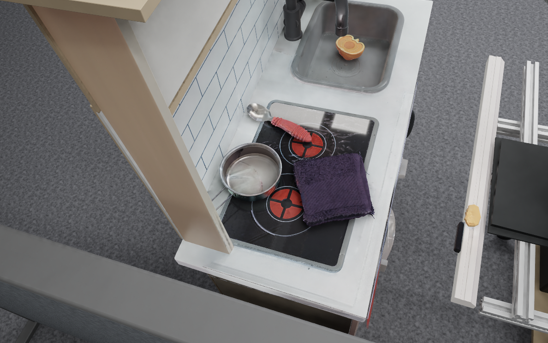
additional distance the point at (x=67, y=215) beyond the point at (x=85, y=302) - 1096 mm
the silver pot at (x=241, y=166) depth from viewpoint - 695 mm
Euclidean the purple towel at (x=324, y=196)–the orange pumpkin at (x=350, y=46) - 384 mm
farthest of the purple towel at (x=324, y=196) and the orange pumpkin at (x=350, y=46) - the orange pumpkin
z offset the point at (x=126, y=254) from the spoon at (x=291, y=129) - 631 mm
